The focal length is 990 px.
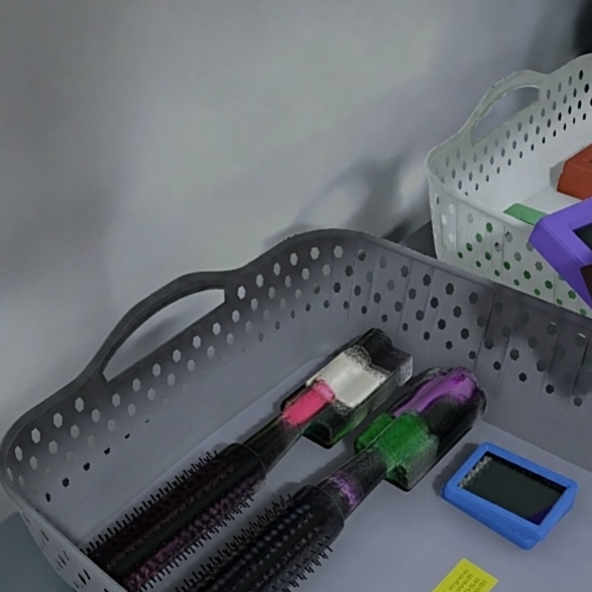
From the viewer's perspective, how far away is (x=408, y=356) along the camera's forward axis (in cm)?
56.1

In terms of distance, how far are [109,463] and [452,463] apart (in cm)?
17.8

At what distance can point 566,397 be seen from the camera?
517 millimetres

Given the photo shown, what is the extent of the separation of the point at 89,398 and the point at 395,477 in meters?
0.158

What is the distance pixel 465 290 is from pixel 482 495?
0.114 m

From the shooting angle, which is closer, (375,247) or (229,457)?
(229,457)

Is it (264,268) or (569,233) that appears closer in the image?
(569,233)

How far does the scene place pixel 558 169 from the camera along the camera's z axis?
2.518 feet

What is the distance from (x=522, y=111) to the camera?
0.716 m

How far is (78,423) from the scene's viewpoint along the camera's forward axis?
1.525ft

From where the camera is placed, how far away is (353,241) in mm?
563

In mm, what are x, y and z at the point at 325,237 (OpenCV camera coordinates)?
(16, -32, 564)

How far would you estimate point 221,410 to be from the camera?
1.783 ft

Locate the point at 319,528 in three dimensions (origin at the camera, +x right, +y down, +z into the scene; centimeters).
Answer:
(1.1, 10.7, 45.0)

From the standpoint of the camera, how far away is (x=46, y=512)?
0.456 metres

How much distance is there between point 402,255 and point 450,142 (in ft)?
0.429

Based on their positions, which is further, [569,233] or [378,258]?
[378,258]
